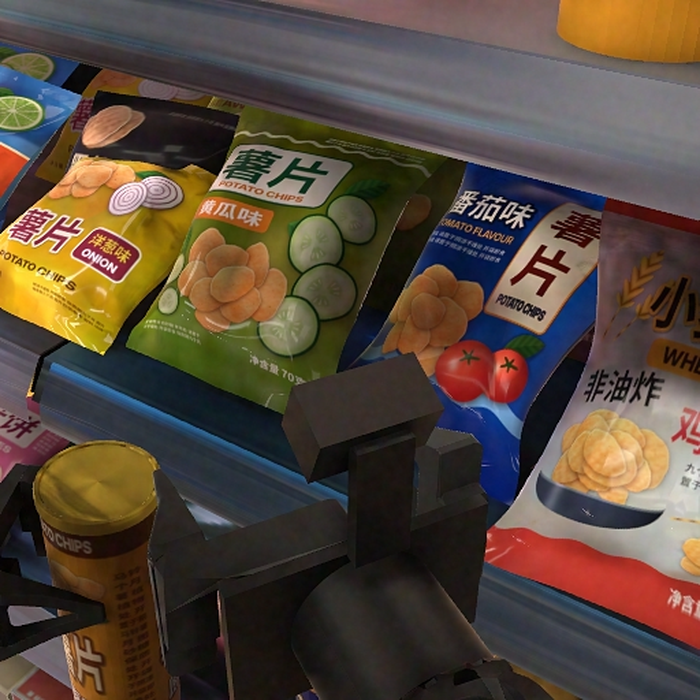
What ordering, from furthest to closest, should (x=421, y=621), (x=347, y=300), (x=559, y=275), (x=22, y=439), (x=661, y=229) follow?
(x=22, y=439) → (x=347, y=300) → (x=559, y=275) → (x=661, y=229) → (x=421, y=621)

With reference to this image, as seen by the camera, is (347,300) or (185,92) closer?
(347,300)

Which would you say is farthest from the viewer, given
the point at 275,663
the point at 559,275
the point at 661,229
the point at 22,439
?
the point at 22,439

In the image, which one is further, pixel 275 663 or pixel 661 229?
pixel 661 229

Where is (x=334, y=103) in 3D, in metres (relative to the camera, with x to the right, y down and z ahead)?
(-0.007, -0.105, 0.413)

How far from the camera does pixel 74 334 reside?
0.685m

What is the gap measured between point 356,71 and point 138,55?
4.79 inches

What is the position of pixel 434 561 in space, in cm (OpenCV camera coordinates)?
(3.1, 7.8, 35.5)

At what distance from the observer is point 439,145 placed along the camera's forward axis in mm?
393

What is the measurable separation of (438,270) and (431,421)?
31.8 centimetres

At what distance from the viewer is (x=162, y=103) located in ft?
2.530

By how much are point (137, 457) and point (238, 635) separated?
0.900ft

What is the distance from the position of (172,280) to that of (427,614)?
404mm

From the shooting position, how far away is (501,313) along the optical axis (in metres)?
0.565

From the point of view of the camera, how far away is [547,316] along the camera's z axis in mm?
562

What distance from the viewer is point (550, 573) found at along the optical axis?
50.6 centimetres

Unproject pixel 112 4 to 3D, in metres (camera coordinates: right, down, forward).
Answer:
(-0.115, -0.167, 0.468)

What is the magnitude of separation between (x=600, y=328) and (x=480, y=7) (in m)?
0.187

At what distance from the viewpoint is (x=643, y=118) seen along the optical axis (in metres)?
0.350

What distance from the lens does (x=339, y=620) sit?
32.0 centimetres

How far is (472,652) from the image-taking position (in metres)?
0.307

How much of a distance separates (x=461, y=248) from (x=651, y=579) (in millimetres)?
235

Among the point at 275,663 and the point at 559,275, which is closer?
the point at 275,663
